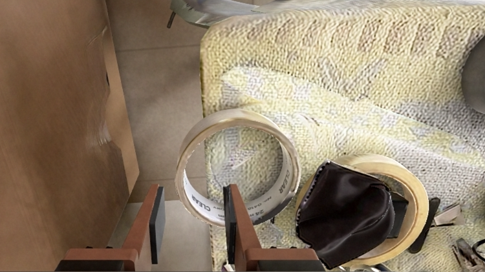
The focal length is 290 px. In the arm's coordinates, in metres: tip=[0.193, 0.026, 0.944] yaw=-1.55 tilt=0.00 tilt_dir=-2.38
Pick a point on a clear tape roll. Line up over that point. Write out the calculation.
Clear tape roll: pixel (205, 210)
Spot straight below the gripper: (199, 60)
Gap right in the image ≈ 0.007 m
Gap up in the image ≈ -0.037 m
Image right, in the arm's axes = (cos(yaw), sin(yaw)) = (cos(-1.55), sin(-1.55)) = (0.021, -1.000)
Image up, in the arm's axes = (-sin(yaw), cos(yaw)) = (1.000, 0.021)
Move = gap right · image right + gap up · image up = 0.007 · (0.021, -1.000) + (-0.037) · (1.000, 0.021) = (-0.037, -0.008) m
Target = tip + move = (0.193, 0.026) + (-0.037, -0.008) = (0.156, 0.018) m
Length of the move = √((-0.037)² + (-0.008)²) = 0.038 m
Lined up before moving (within 0.02 m)? 0.038 ≥ 0.02, so no
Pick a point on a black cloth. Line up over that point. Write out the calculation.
Black cloth: pixel (329, 212)
Spot straight below the gripper: (199, 60)
Gap right in the image ≈ 0.104 m
Gap up in the image ≈ -0.036 m
Image right, in the arm's axes = (cos(yaw), sin(yaw)) = (cos(-1.55), sin(-1.55)) = (0.021, -1.000)
Image up, in the arm's axes = (-sin(yaw), cos(yaw)) = (1.000, 0.021)
Move = gap right · image right + gap up · image up = 0.104 · (0.021, -1.000) + (-0.036) · (1.000, 0.021) = (-0.034, -0.105) m
Target = tip + move = (0.193, 0.026) + (-0.034, -0.105) = (0.159, -0.079) m
Length of the move = √((-0.034)² + (-0.105)²) = 0.110 m
Lined up before moving (within 0.02 m)? 0.110 ≥ 0.02, so no
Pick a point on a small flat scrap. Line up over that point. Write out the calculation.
Small flat scrap: pixel (450, 218)
Spot straight below the gripper: (199, 60)
Gap right in the image ≈ 0.227 m
Gap up in the image ≈ -0.060 m
Image right, in the arm's axes = (cos(yaw), sin(yaw)) = (cos(-1.55), sin(-1.55)) = (0.021, -1.000)
Image up, in the arm's axes = (-sin(yaw), cos(yaw)) = (1.000, 0.021)
Move = gap right · image right + gap up · image up = 0.227 · (0.021, -1.000) + (-0.060) · (1.000, 0.021) = (-0.055, -0.228) m
Target = tip + move = (0.193, 0.026) + (-0.055, -0.228) = (0.138, -0.202) m
Length of the move = √((-0.055)² + (-0.228)²) = 0.235 m
Lined up before moving (within 0.02 m)? 0.235 ≥ 0.02, so no
